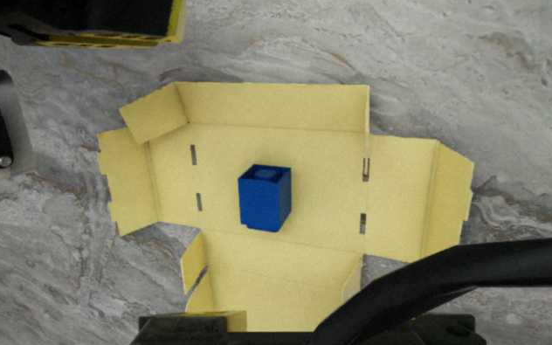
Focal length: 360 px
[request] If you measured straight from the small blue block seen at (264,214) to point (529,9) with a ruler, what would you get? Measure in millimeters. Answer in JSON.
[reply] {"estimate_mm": 205}
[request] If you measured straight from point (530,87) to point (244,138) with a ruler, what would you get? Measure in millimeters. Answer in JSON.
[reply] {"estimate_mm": 191}
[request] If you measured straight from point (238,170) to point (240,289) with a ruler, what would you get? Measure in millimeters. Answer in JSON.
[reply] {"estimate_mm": 122}
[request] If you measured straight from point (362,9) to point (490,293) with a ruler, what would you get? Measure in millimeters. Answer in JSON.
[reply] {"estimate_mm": 224}
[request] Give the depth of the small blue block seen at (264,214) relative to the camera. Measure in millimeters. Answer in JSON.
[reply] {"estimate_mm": 267}
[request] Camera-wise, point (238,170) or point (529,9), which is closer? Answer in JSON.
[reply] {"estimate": "point (529,9)"}
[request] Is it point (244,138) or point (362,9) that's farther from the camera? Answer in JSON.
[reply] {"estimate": "point (244,138)"}
